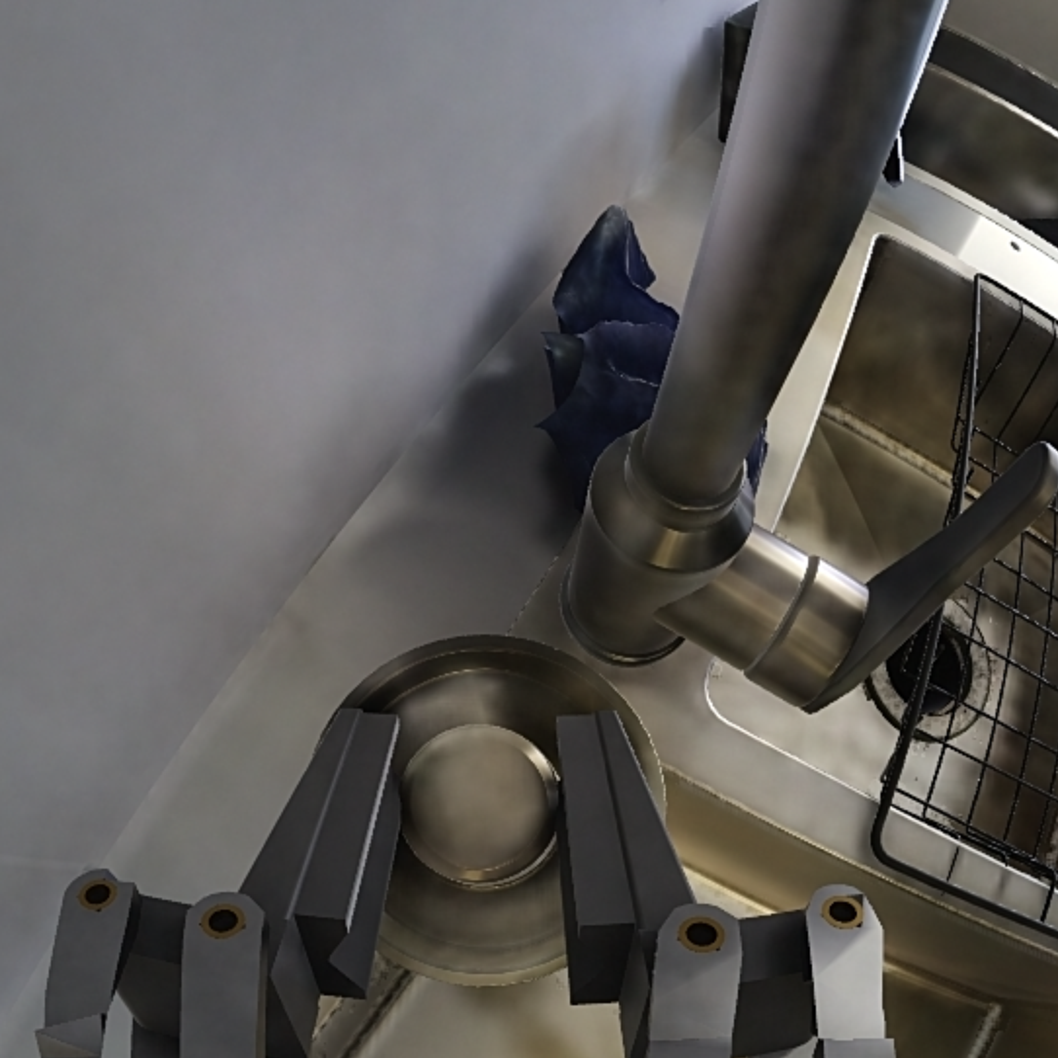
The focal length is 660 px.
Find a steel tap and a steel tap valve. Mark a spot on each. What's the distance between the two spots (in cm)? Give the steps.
Steel tap: at (639, 518), depth ~ 15.3 cm
Steel tap valve: at (816, 639), depth ~ 15.5 cm
Offset across the image ~ 5.8 cm
Depth offset = 15.5 - 15.3 = 0.2 cm
Total distance = sqrt(offset across the image**2 + depth offset**2) = sqrt(5.8**2 + 0.2**2) = 5.8 cm
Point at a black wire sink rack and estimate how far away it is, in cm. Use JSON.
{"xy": [918, 690], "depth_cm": 20.7}
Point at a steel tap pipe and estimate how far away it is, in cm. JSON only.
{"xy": [818, 98], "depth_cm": 6.1}
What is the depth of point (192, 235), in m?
0.118
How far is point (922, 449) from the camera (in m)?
0.453
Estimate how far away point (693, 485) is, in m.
0.139
